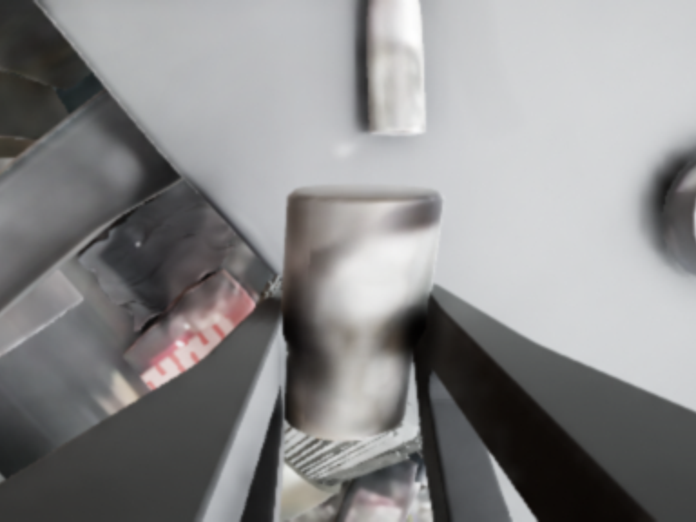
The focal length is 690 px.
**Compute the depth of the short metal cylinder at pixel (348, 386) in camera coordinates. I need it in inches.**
3.8in

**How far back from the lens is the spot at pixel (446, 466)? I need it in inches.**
3.6in

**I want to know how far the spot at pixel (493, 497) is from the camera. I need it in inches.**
3.5in

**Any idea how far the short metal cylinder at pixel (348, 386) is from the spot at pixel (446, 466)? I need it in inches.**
0.7in

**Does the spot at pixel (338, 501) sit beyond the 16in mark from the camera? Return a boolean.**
True

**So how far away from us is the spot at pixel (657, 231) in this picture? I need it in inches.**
8.0in

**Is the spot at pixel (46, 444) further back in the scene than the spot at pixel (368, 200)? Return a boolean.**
True

